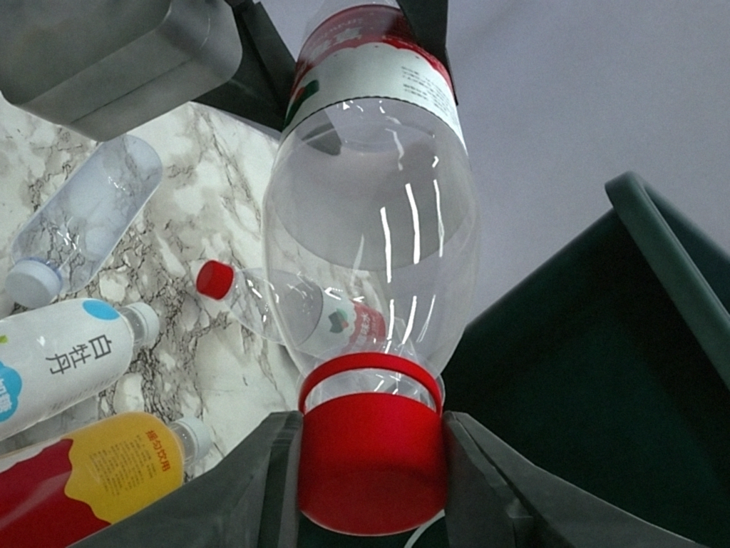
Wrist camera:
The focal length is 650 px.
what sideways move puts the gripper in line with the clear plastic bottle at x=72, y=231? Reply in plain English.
About 19.4 centimeters to the left.
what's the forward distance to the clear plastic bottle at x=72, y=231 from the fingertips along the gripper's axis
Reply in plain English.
Looks like 26.0 centimeters.
